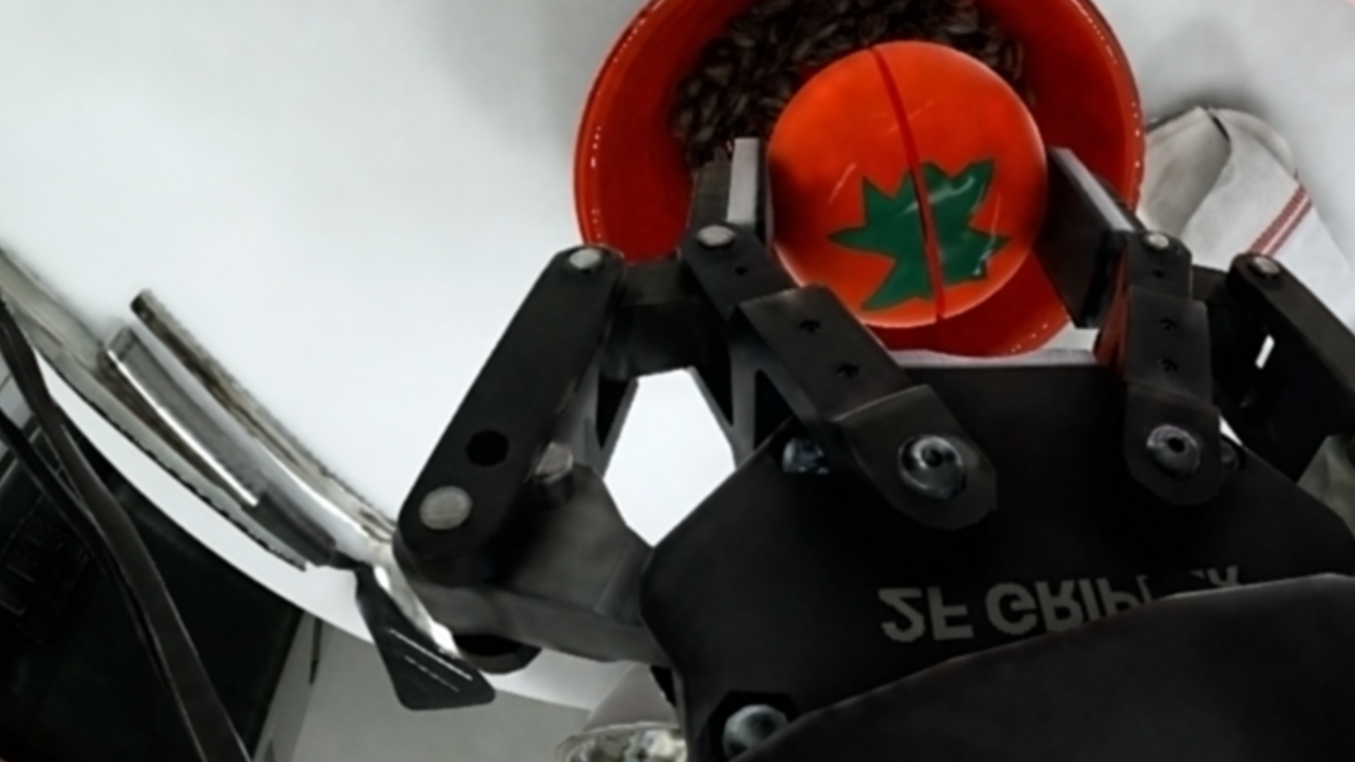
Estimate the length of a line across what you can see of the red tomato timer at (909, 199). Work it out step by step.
Real span ~ 5.6 cm
Opposite edges: (899, 40), (917, 325)
Span in pixels = sqrt((917 - 899)**2 + (325 - 40)**2) = 286 px
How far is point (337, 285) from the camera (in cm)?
30.2
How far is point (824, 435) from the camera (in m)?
0.081
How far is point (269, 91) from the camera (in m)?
0.250
